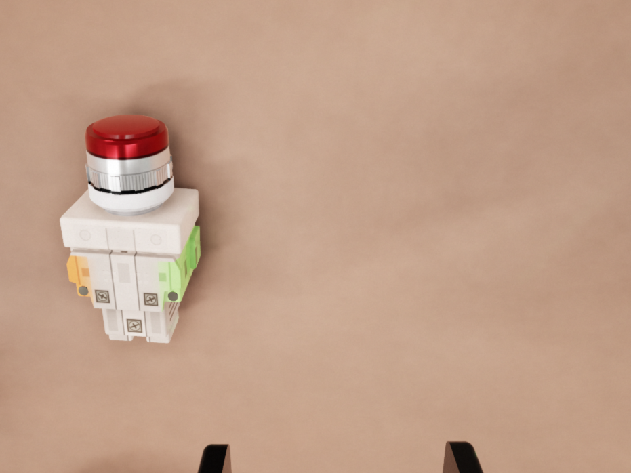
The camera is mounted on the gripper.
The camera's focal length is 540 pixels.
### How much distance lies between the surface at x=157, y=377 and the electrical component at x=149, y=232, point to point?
87mm.

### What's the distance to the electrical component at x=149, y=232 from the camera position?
170mm.

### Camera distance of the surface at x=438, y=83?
183mm.

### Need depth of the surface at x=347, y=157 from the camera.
193mm.

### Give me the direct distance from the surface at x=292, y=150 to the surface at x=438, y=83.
55mm.

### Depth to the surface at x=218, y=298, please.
215mm.

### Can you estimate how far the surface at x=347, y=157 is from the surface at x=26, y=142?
114mm.

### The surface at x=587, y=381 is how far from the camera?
231mm.

